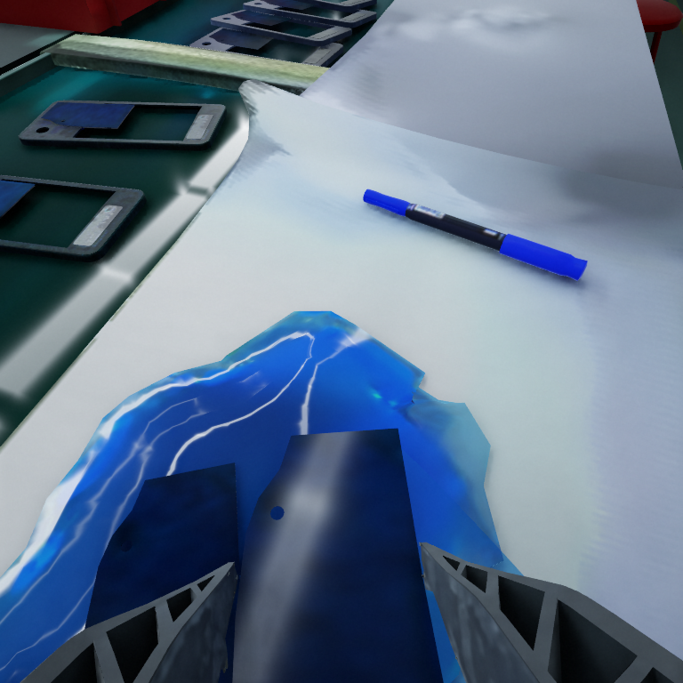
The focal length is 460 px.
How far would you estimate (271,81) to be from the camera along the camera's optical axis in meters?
0.444

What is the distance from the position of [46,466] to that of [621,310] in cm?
27.8

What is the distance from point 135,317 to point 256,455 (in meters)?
0.113

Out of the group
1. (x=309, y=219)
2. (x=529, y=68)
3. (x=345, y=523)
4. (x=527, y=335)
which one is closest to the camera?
(x=345, y=523)

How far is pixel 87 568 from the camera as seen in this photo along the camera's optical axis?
5.90 inches

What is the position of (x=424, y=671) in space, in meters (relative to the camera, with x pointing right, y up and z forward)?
(0.018, -0.072, 0.100)

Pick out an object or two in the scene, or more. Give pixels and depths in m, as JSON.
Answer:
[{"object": "marker pen", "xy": [396, 206], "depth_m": 0.286}]

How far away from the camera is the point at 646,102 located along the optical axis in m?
0.395

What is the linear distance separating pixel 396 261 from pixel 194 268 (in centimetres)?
11.5

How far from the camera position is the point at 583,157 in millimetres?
337

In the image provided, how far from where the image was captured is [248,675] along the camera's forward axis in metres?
0.099

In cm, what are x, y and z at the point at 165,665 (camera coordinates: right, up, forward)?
(-2.4, -4.5, 6.4)

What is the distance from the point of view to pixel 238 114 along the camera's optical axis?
42.9 cm

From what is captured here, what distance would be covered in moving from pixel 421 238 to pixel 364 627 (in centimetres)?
21.8

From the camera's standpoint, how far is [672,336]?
0.749 ft

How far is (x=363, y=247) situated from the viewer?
0.272 m

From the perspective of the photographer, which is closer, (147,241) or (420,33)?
(147,241)

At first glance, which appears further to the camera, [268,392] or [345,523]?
[268,392]
